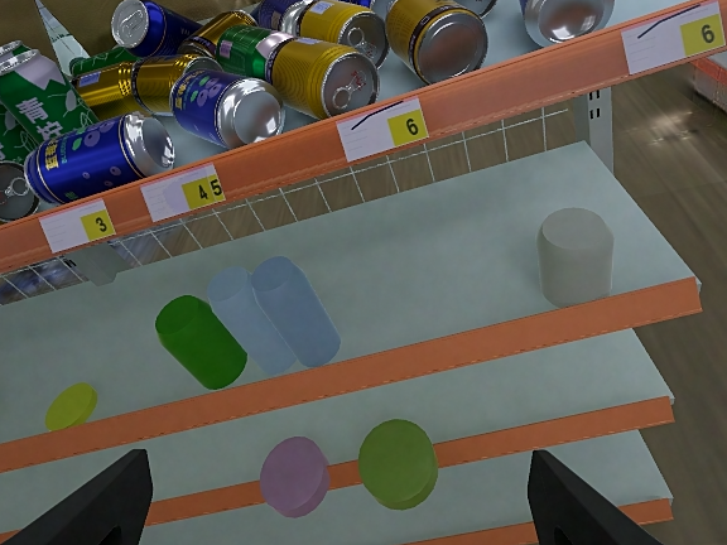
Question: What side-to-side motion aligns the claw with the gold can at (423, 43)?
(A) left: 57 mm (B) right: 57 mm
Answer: (B) right: 57 mm

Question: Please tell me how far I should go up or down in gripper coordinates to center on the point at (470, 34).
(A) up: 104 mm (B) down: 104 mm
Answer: (A) up: 104 mm

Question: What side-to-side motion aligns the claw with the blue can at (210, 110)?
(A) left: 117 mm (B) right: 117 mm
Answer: (A) left: 117 mm

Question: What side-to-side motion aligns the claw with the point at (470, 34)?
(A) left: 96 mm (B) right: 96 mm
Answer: (B) right: 96 mm

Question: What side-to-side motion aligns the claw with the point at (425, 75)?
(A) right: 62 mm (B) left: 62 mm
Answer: (A) right: 62 mm

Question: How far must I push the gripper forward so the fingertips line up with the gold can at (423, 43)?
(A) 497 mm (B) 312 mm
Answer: (B) 312 mm

